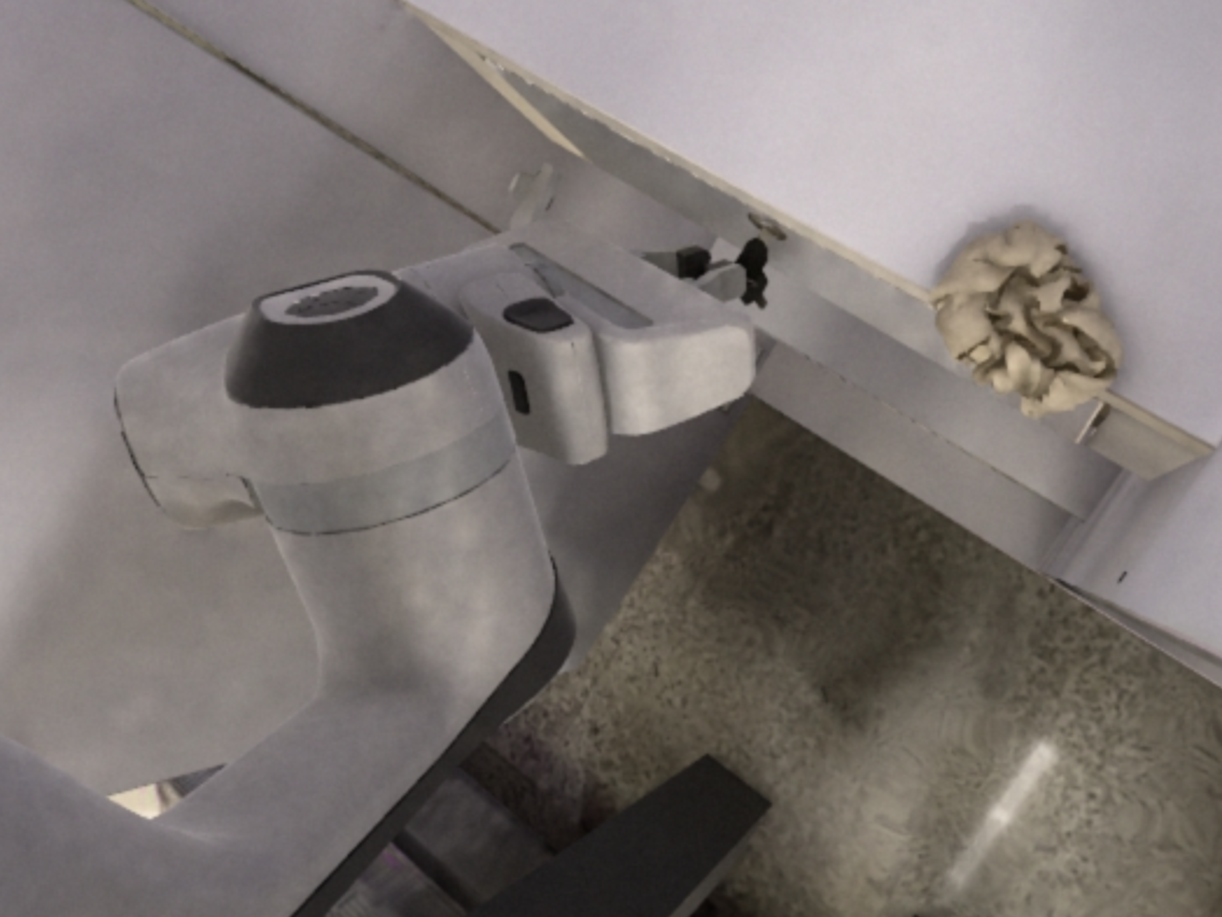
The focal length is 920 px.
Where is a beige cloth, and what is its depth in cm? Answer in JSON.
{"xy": [1076, 360], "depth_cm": 39.5}
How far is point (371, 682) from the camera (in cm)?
33.7
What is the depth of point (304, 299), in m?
0.336
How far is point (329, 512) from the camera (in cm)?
31.3
